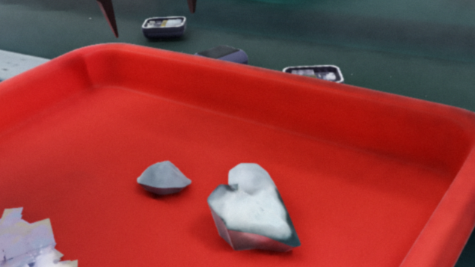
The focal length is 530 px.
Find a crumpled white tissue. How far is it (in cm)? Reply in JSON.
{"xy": [247, 194], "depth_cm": 25.3}
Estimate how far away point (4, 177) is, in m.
0.323
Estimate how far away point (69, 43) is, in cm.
56.1
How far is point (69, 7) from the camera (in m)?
0.698
